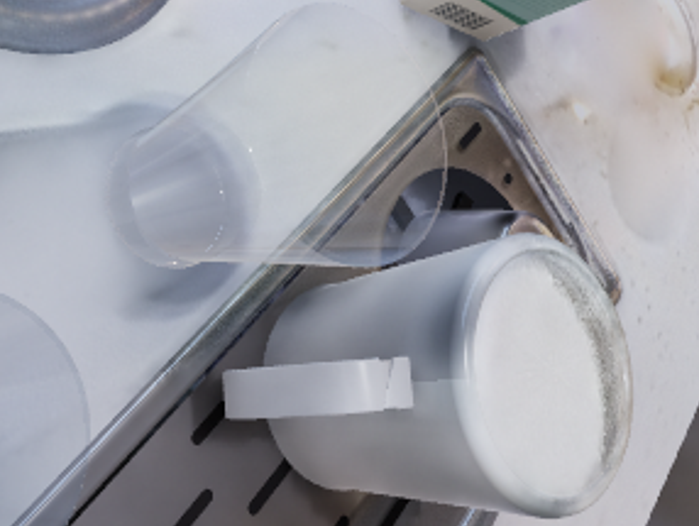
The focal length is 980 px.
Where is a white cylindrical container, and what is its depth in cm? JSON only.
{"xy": [529, 431], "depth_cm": 30.9}
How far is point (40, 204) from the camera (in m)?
0.336
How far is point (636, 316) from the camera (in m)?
0.544
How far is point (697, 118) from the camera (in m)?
0.635
